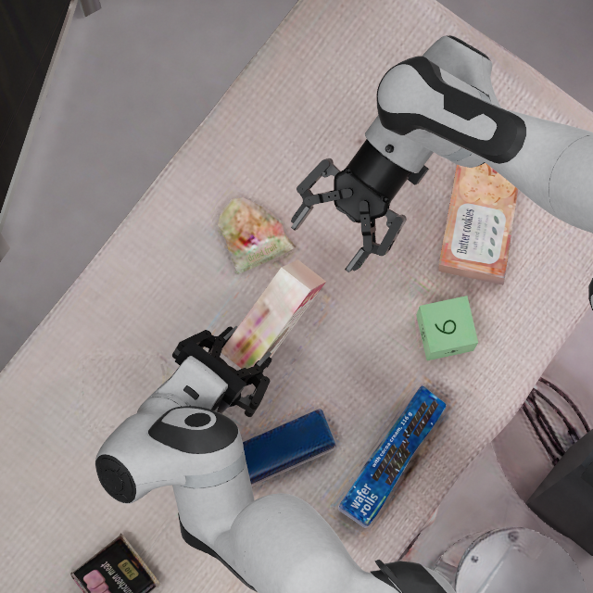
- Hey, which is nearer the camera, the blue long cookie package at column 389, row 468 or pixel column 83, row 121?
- The blue long cookie package at column 389, row 468.
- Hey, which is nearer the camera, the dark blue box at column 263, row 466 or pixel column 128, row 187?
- The dark blue box at column 263, row 466.
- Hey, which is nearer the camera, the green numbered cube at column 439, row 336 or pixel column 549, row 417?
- The green numbered cube at column 439, row 336.
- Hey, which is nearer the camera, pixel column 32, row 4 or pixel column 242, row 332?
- Pixel column 242, row 332.
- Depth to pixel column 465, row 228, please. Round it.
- 10 feet.
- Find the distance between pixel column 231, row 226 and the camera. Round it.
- 10 feet.
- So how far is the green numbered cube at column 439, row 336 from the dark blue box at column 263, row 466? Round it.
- 1 foot.
